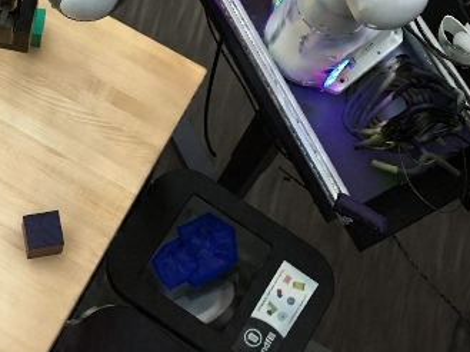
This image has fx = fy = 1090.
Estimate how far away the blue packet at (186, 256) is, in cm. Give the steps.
Actual size: about 18.3 cm
Endpoints: (155, 272), (235, 232)
Size in pixels = sqrt((235 - 155)^2 + (272 - 232)^2) = 89 px
Distance = focal length * actual size / size in pixels = 1090 * 18.3 / 89 = 224.1 cm
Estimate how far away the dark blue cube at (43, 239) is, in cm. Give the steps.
Actual size: about 6.3 cm
Endpoints: (39, 213), (46, 256)
Size in pixels = sqrt((46 - 39)^2 + (256 - 213)^2) = 44 px
Distance = focal length * actual size / size in pixels = 1090 * 6.3 / 44 = 156.1 cm
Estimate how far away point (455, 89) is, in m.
1.696
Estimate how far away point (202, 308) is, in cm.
216.4
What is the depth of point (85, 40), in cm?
167.4
